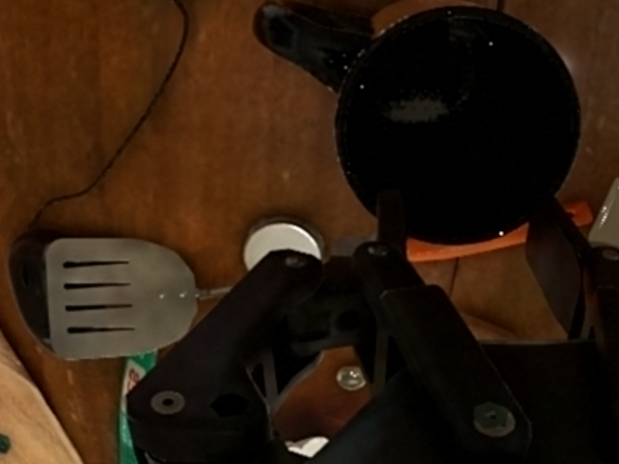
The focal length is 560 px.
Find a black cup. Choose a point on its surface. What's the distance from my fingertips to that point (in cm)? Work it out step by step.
Where the fingertips would meet: at (465, 218), depth ≈ 17.1 cm
Black cup: at (449, 74), depth ≈ 25.7 cm
Ahead = object depth − fingertip depth = 25.7 − 17.1 = 8.6 cm
Right of the fingertips ≈ 1.3 cm
Down from the fingertips ≈ -6.8 cm
Straight-line distance = √(ahead² + right² + down²) = √(8.6² + 1.3² + (-6.8)²) = 11.0 cm
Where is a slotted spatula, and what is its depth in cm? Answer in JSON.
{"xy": [159, 270], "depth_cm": 30.4}
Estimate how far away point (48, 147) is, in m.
0.288
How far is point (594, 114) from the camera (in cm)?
26.7
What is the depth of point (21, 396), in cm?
35.6
